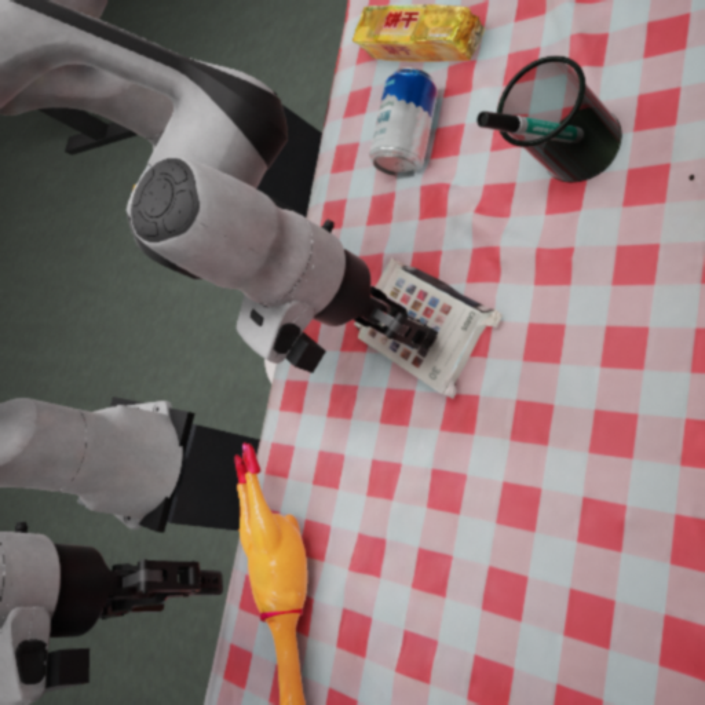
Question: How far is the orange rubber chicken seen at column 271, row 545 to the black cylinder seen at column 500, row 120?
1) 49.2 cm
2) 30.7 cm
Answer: 1

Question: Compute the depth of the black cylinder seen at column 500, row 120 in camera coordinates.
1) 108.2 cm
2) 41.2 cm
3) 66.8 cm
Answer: 3

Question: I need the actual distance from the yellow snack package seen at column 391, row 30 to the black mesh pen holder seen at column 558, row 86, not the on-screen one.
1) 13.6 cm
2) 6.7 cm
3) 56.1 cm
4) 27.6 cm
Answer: 4

